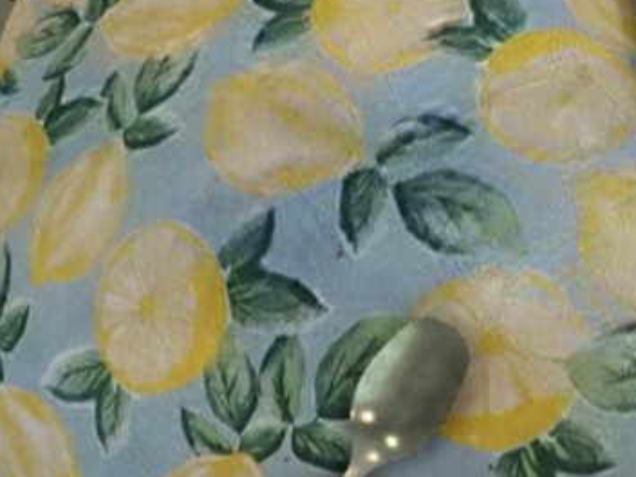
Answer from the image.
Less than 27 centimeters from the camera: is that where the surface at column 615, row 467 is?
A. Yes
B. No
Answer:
A. Yes
